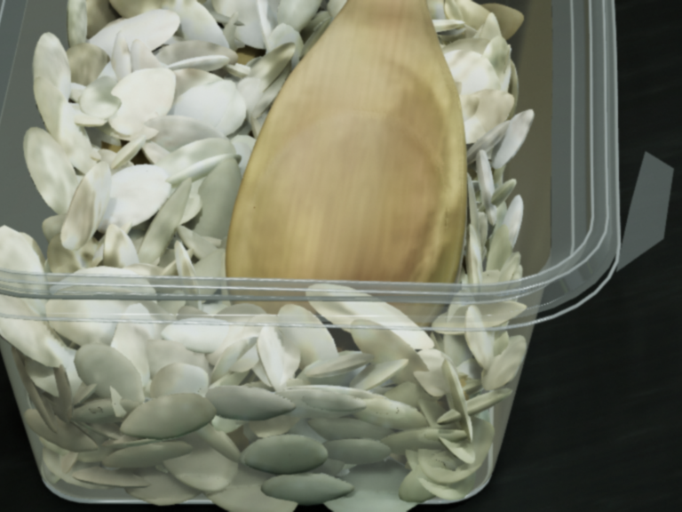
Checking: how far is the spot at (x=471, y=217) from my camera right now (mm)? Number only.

720

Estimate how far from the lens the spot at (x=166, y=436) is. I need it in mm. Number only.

675

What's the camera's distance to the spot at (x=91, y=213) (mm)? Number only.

702

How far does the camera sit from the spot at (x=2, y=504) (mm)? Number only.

695

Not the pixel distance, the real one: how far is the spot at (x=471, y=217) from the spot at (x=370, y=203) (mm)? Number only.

23

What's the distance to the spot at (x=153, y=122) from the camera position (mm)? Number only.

746

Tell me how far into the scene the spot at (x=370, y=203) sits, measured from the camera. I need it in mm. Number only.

712

